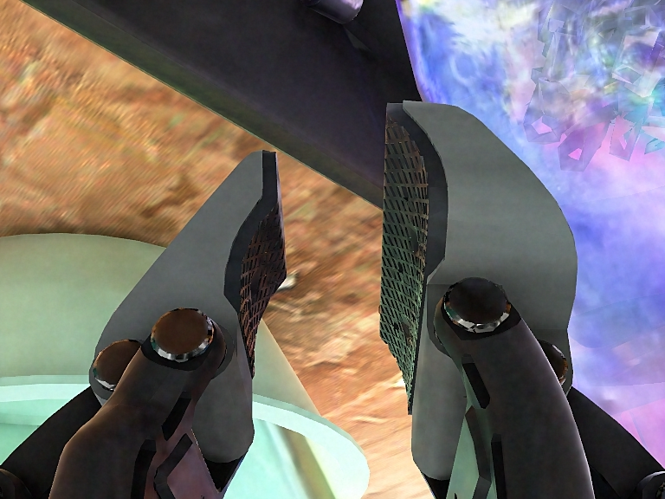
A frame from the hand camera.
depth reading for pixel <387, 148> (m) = 0.10
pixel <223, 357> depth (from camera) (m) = 0.09
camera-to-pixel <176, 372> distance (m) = 0.08
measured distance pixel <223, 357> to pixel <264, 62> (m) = 0.11
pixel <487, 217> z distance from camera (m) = 0.09
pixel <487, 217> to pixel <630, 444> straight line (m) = 0.04
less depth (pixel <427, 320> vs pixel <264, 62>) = pixel <427, 320>
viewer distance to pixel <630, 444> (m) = 0.09
